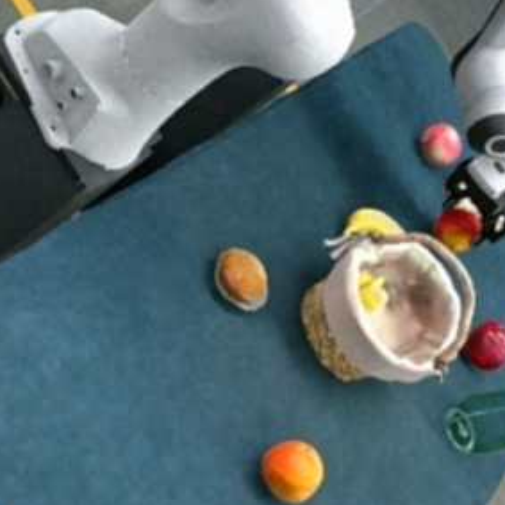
The distance between the lens and the cloth lined basket at (357, 338) is 1.2 m.
The camera's distance to the dark red fruit at (493, 345) comes out to 1.5 m.
